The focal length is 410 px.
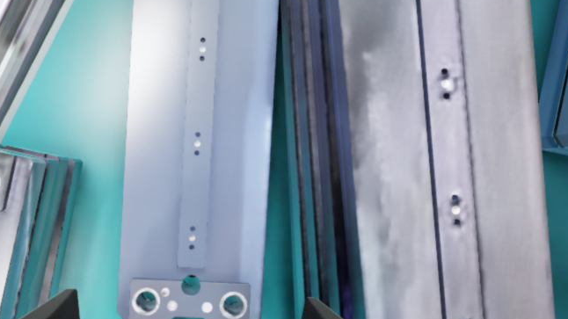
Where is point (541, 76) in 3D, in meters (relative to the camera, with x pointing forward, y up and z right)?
(0.201, 0.035, 0.107)

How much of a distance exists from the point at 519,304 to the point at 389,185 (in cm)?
4.9

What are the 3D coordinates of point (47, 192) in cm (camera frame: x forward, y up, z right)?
(12.5, -1.1, -8.1)

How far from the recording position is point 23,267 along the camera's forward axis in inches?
4.65

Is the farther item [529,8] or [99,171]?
[99,171]

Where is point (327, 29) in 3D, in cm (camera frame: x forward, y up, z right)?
(12.9, 3.9, 1.1)

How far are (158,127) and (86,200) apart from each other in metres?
0.050

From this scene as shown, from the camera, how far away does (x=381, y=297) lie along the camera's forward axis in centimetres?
11.6

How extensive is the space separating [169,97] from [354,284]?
8.8 centimetres

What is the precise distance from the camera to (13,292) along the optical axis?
11.2cm

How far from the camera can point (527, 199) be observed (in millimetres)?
125

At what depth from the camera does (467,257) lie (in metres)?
0.119

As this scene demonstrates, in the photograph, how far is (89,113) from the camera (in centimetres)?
15.9

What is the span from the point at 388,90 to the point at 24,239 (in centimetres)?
11.6

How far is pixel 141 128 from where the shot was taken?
14.0 centimetres

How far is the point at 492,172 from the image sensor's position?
0.405 feet

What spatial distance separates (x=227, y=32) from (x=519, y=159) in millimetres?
99

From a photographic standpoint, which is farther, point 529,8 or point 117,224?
point 117,224

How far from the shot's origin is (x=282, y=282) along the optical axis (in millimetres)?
174

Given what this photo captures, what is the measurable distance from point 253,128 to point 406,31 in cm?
5.8
